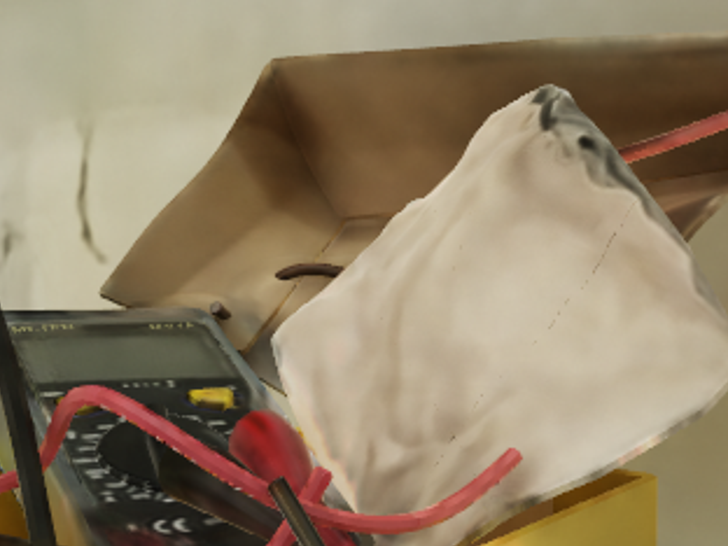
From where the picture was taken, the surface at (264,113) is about 597 mm away.
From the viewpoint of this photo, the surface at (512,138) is 469 mm away.
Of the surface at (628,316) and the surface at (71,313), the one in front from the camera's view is the surface at (628,316).
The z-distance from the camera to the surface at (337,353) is 491 mm.
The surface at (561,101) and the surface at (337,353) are 91 mm apart.
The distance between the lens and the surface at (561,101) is 455 mm.
